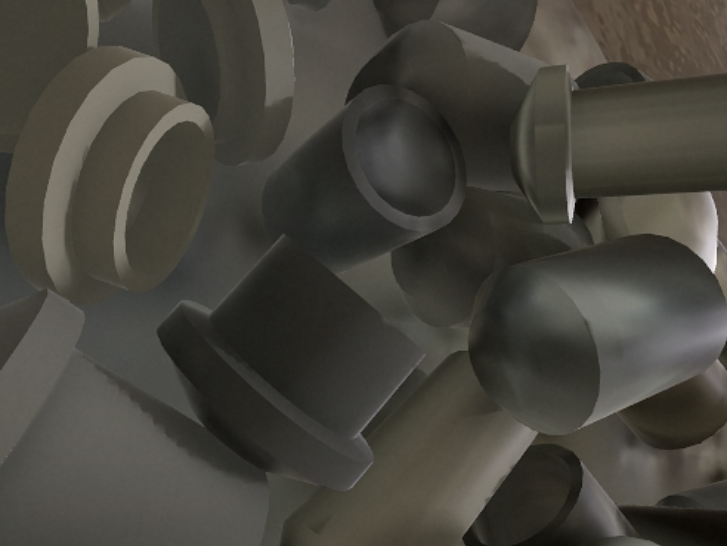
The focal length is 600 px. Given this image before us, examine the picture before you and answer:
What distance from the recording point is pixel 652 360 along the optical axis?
0.377 ft

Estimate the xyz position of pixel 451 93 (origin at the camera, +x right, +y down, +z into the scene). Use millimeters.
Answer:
(20, -41, 137)

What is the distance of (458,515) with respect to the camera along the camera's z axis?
0.394 ft

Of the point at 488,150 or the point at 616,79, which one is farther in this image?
the point at 616,79

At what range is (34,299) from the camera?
0.083 metres

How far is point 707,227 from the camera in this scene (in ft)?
0.531

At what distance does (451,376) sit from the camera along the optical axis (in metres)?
0.139

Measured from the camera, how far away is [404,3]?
0.164 m

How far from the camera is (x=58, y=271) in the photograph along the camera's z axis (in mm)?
92

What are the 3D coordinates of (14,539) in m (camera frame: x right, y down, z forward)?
(-0.043, 0.033, 0.072)

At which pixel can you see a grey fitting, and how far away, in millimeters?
(95,125), 88 millimeters

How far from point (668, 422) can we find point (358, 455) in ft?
0.394

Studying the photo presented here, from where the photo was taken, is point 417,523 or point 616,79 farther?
point 616,79

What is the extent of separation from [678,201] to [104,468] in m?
0.148

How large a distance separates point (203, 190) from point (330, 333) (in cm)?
4.4

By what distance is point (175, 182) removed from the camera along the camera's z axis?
11.8 centimetres

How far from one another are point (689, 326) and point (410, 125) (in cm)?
7.0

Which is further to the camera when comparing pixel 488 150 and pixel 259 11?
pixel 488 150
